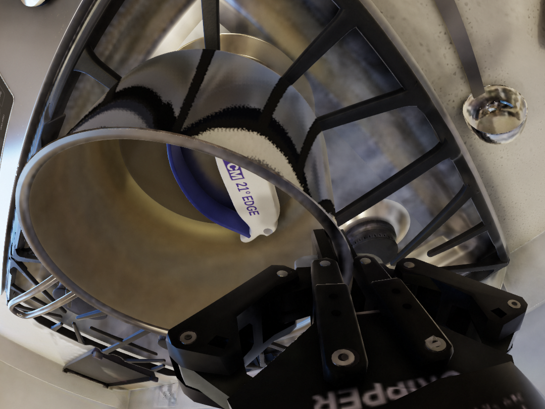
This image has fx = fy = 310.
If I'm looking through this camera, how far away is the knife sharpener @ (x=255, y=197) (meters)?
0.211 m
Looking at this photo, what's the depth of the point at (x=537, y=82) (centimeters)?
20.6 cm
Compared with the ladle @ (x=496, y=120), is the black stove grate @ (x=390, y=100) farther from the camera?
No
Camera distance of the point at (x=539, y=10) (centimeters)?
15.8 cm
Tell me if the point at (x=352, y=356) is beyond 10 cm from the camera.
No
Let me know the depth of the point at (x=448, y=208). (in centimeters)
26.0 cm
